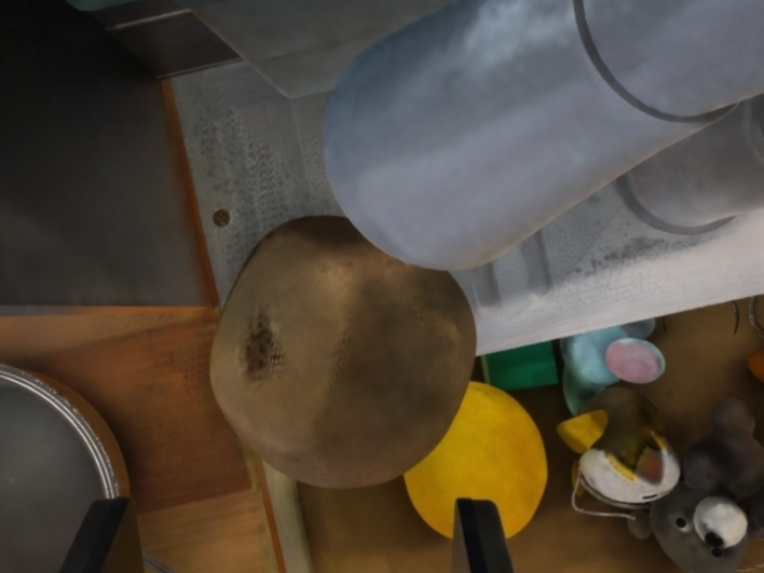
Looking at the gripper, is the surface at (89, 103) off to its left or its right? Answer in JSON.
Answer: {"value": "left"}
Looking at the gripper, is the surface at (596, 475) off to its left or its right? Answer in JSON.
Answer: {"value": "right"}
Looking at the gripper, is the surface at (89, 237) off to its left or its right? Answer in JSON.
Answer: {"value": "left"}
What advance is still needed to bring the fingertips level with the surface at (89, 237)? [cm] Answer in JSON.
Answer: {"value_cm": 3}
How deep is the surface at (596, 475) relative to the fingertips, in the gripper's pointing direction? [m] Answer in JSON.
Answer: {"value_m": 0.13}
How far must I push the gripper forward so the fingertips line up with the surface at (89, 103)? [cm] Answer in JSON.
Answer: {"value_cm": 6}
